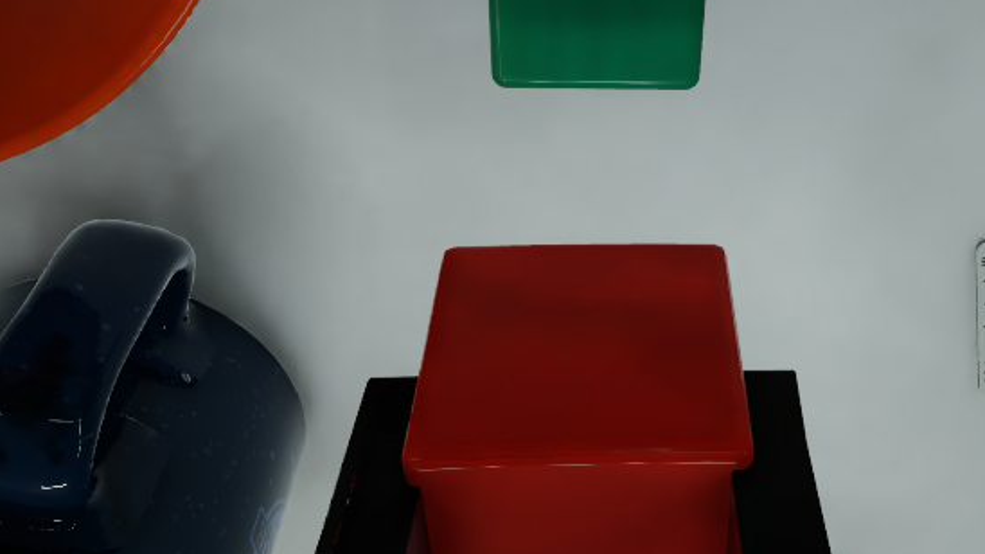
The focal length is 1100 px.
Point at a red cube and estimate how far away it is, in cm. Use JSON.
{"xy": [518, 457], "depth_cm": 9.1}
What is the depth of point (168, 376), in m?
0.263
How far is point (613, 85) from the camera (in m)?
0.153
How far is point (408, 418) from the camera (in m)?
0.099
